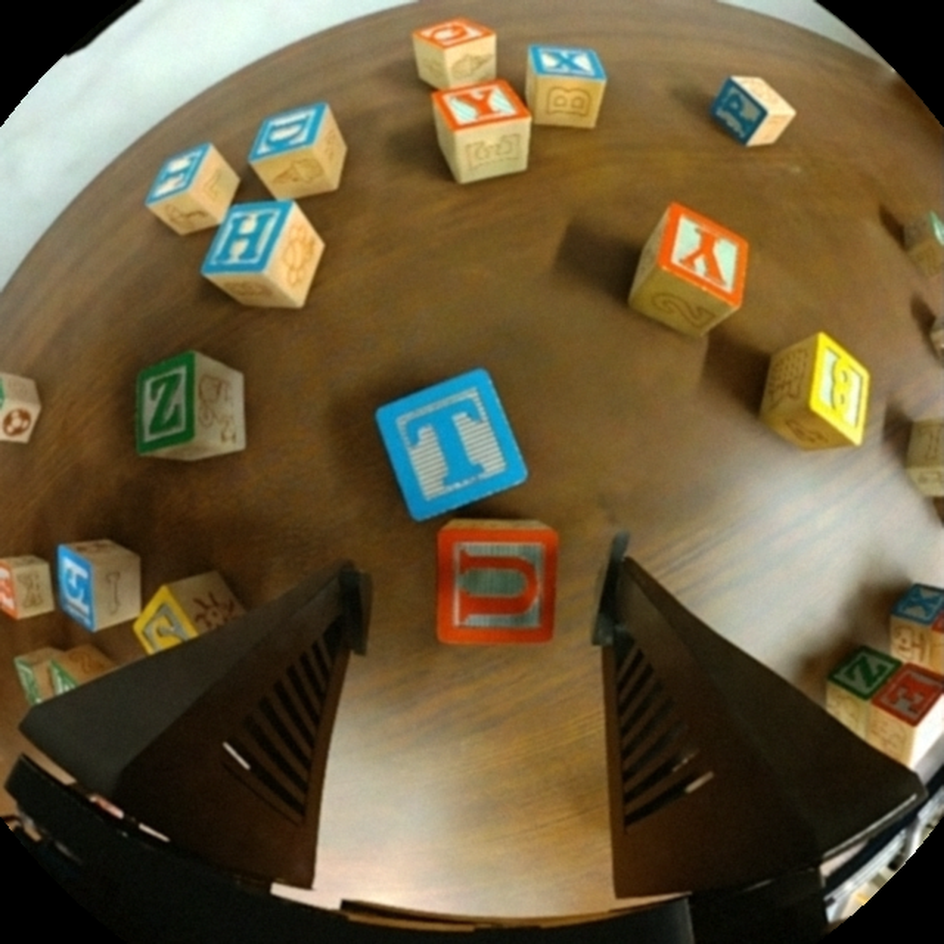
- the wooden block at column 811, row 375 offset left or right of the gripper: Right: 4.2 inches.
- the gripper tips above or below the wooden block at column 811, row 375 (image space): Below.
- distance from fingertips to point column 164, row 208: 8.0 inches.
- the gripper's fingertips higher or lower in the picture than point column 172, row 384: Lower.
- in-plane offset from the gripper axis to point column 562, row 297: Right: 1.1 inches; up: 2.4 inches.
